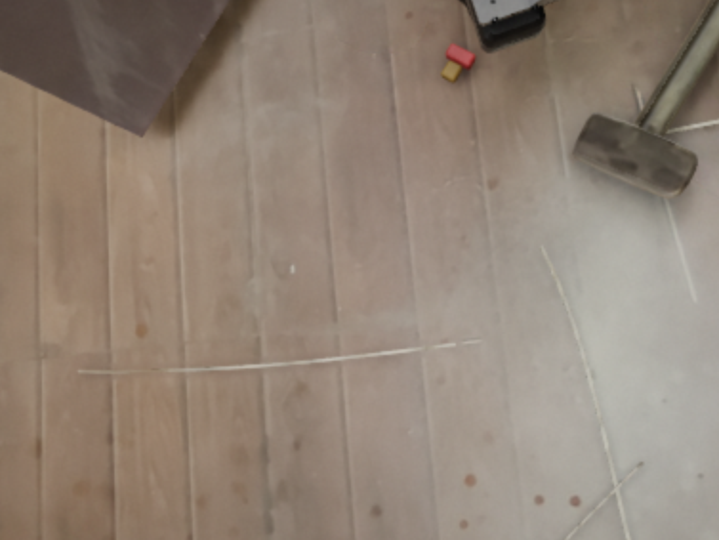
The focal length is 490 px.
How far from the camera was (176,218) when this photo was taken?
521 millimetres

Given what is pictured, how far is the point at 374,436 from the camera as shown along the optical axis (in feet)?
1.50

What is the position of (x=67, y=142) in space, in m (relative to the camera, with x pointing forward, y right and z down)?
(0.558, -0.296, -0.136)

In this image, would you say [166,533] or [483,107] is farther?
[166,533]

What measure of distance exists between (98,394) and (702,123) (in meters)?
0.63

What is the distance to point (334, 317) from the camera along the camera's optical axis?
47.4cm

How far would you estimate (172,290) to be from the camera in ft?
1.70

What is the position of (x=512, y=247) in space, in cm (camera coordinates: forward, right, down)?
(43.5, 14.3, -2.2)

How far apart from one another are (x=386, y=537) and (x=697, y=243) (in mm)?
381

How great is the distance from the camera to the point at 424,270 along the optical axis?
0.46 metres

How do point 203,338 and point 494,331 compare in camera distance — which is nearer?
point 494,331

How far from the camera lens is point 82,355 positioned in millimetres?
536

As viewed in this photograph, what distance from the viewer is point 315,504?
468mm

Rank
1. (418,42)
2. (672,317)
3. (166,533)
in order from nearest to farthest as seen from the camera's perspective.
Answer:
1. (672,317)
2. (418,42)
3. (166,533)

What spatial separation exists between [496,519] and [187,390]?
31.0 cm

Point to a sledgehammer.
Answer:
(643, 144)

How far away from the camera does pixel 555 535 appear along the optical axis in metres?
0.41

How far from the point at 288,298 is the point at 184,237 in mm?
125
